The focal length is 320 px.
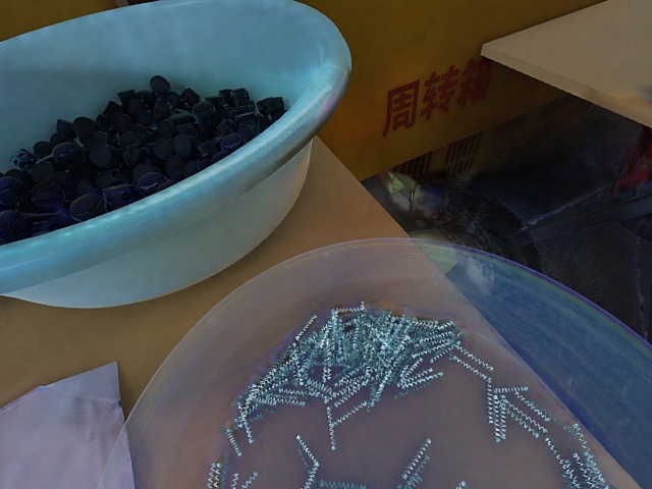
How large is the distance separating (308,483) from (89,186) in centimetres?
21.9

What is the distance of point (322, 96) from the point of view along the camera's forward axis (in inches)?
5.93

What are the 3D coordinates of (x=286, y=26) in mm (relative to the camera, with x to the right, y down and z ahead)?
(-31, -171, 251)

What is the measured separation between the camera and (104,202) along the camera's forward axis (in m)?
0.161

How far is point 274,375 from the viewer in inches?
6.30

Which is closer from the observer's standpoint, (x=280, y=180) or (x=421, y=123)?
(x=280, y=180)

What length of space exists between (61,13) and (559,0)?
716mm

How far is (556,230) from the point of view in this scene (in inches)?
28.75

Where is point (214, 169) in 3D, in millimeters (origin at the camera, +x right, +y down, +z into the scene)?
(-42, -28, 121)

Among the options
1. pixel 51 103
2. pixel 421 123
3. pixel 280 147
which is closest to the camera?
pixel 280 147

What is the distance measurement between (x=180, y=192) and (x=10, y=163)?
25.1 centimetres

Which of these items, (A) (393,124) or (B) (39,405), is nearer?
(B) (39,405)

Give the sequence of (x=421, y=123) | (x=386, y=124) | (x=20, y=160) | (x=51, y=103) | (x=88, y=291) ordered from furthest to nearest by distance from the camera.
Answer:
1. (x=421, y=123)
2. (x=386, y=124)
3. (x=51, y=103)
4. (x=20, y=160)
5. (x=88, y=291)

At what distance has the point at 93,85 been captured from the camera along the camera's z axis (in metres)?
0.302

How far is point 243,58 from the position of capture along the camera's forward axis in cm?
29.8

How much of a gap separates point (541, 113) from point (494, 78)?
421mm

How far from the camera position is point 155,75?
304 mm

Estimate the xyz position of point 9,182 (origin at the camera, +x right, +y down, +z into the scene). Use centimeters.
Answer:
(-19.8, -3.9, 20.0)

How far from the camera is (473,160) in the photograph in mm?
875

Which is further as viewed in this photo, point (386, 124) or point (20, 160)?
point (386, 124)

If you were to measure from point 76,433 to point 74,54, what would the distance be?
1.027ft

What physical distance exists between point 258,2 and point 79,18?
0.163m

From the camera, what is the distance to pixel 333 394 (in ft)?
0.496
